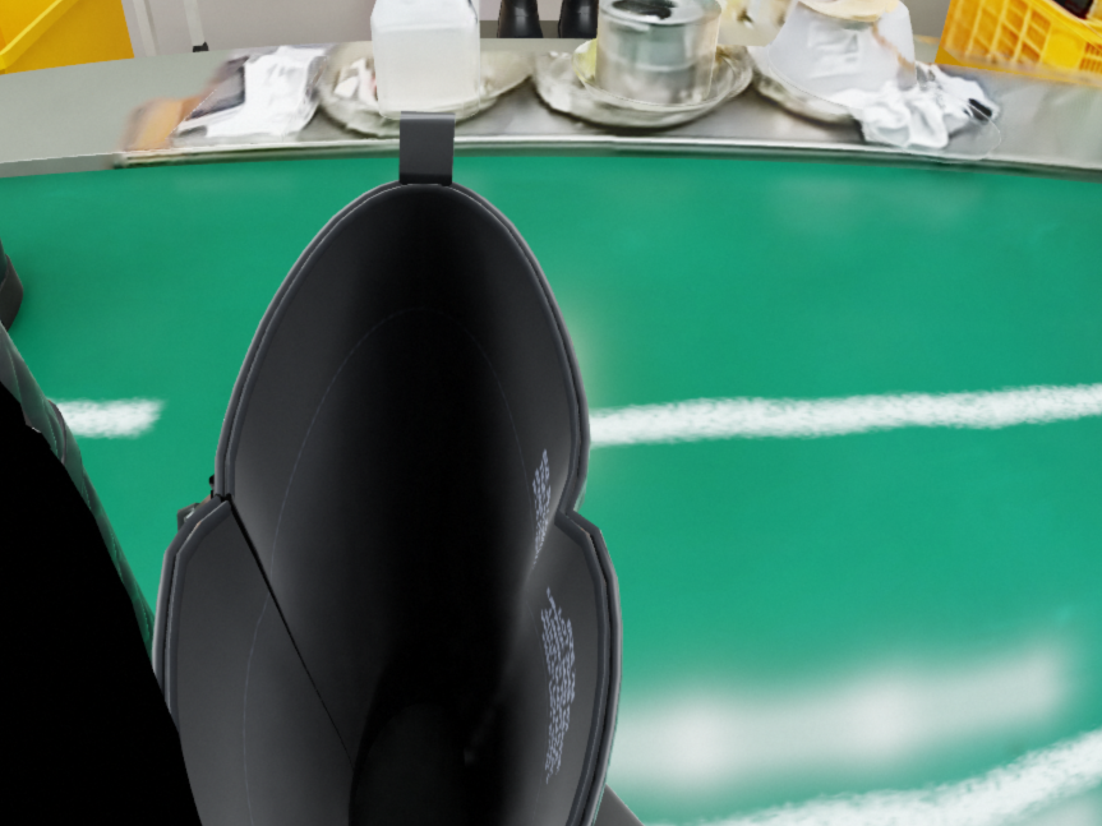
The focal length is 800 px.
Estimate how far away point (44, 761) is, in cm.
1.5
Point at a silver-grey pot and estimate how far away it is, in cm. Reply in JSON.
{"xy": [639, 74], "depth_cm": 81.9}
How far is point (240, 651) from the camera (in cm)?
11.8
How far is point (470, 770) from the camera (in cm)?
21.7
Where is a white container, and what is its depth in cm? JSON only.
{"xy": [436, 12], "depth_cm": 74.8}
